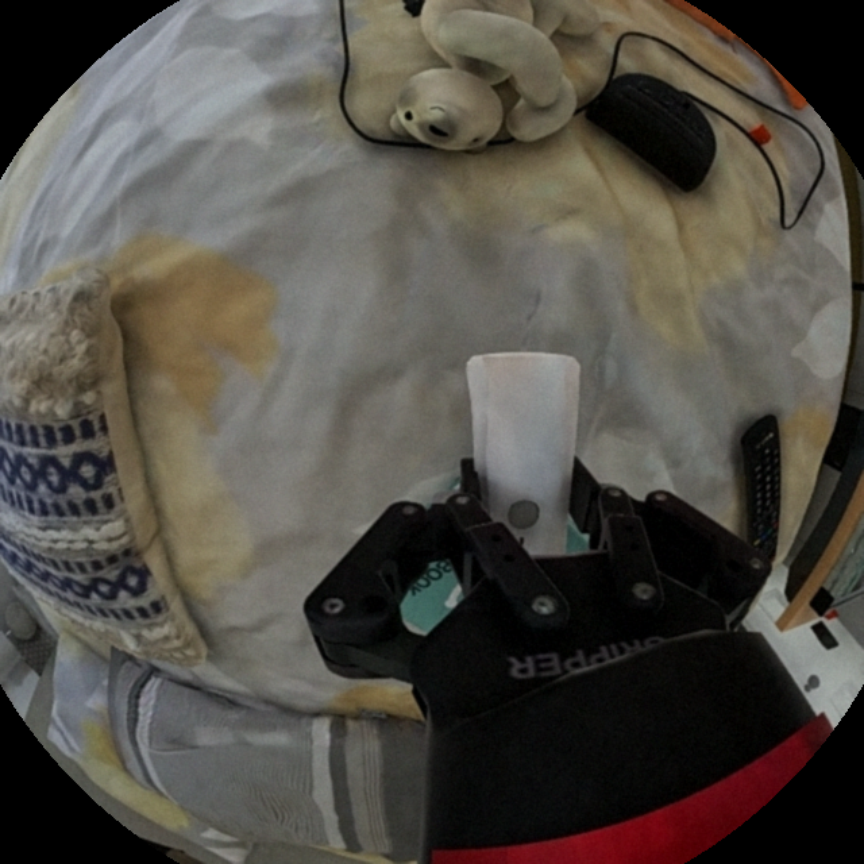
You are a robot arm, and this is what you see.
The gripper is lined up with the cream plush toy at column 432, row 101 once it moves 4 cm to the left and 19 cm up.
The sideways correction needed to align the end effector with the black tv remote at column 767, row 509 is 29 cm to the right.
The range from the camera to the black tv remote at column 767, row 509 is 22 cm.
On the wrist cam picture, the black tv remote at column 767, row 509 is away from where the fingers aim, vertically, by 7 cm down.
